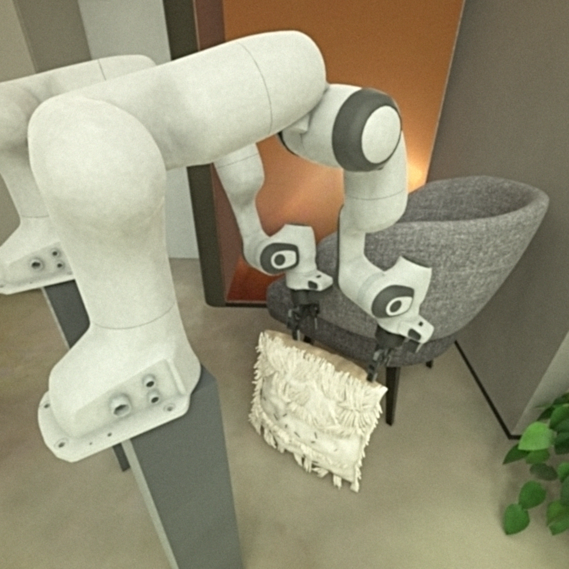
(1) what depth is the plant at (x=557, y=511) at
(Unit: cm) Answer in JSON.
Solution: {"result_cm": 91.3}
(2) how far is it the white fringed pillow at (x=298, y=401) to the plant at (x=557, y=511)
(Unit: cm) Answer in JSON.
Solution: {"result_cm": 72.9}
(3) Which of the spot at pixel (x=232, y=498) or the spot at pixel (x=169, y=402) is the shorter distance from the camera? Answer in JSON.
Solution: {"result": "spot at pixel (x=169, y=402)"}
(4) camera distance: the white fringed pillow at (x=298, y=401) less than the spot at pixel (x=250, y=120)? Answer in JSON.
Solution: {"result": false}
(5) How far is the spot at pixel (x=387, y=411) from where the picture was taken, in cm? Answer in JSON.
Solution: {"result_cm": 131.6}
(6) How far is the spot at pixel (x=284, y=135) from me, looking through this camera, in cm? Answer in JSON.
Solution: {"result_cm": 54.1}
